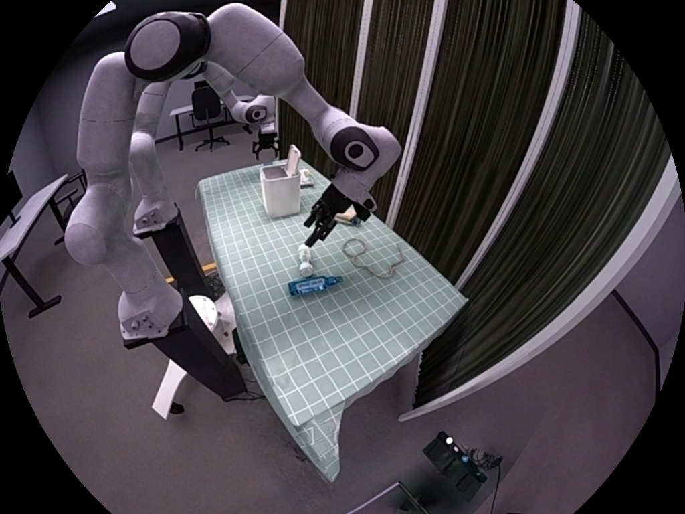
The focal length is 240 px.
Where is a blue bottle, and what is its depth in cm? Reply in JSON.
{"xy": [312, 282], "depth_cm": 63.6}
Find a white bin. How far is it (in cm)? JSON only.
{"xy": [277, 197], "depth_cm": 83.4}
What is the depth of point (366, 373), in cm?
50.8
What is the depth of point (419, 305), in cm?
66.4
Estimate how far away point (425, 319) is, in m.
0.630
